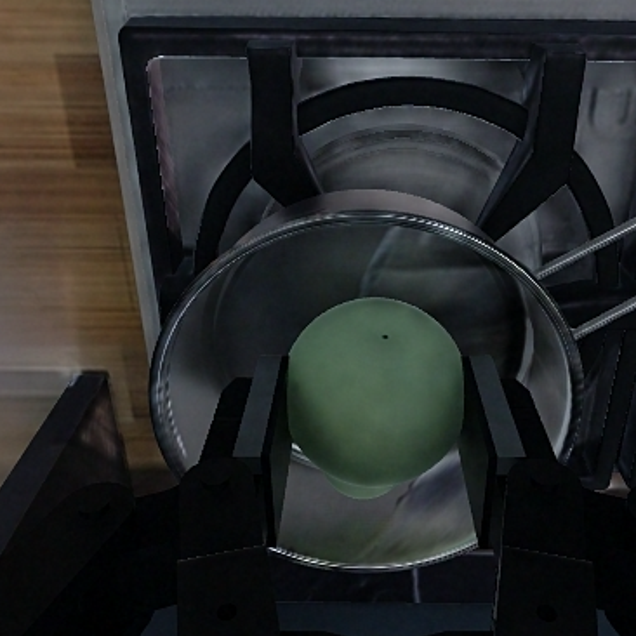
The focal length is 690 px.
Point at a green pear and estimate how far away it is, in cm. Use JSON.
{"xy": [362, 419], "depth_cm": 13.6}
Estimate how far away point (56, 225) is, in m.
0.201
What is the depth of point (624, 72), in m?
0.169
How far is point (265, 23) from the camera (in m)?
0.160
